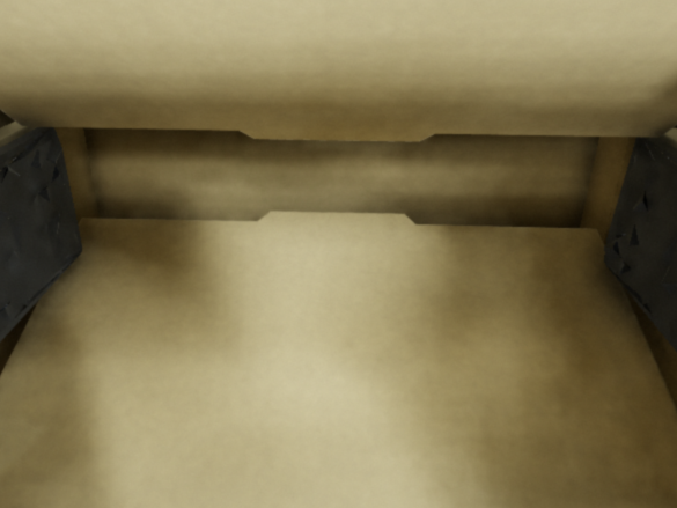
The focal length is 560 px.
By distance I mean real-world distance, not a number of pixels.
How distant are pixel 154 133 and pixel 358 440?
0.227ft

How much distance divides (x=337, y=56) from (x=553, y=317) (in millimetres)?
53

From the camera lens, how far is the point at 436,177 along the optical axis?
4.32 inches

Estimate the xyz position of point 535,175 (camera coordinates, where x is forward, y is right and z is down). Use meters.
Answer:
(0.109, 0.038, -0.015)

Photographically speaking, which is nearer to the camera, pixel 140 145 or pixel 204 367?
pixel 204 367

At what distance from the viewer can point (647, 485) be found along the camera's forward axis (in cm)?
7.0

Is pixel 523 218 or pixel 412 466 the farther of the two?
pixel 523 218

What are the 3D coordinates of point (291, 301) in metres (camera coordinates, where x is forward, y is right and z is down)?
(0.091, -0.008, 0.008)

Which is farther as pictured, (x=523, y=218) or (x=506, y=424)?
(x=523, y=218)

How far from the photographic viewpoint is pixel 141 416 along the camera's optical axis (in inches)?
2.99

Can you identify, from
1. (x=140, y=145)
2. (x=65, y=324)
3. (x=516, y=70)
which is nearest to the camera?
(x=516, y=70)

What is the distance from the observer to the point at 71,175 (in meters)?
0.104

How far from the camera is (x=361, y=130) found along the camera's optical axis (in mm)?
83

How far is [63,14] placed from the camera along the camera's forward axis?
0.058 meters

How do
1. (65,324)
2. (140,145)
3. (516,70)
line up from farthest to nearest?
(140,145), (65,324), (516,70)

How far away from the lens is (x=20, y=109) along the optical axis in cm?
7.9

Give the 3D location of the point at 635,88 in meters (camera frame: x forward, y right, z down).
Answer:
(0.070, 0.037, -0.020)

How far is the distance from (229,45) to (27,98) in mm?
33

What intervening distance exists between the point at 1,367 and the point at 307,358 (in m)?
0.051

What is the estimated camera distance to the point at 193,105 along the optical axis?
0.252ft

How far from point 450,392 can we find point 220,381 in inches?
1.29

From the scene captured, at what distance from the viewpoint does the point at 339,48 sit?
63 mm

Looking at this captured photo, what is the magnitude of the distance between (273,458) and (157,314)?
1.22 inches
